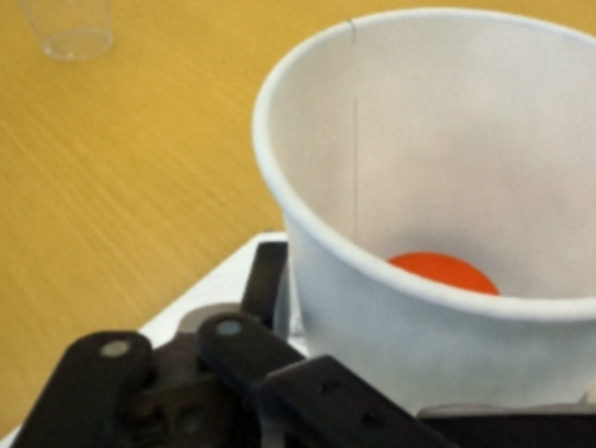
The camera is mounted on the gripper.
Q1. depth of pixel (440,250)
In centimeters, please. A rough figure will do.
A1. 19 cm

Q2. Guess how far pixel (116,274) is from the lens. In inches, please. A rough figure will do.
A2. 13 in

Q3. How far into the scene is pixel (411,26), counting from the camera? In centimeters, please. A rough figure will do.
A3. 15 cm

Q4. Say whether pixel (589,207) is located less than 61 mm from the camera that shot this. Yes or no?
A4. no

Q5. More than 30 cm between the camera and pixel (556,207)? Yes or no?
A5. no

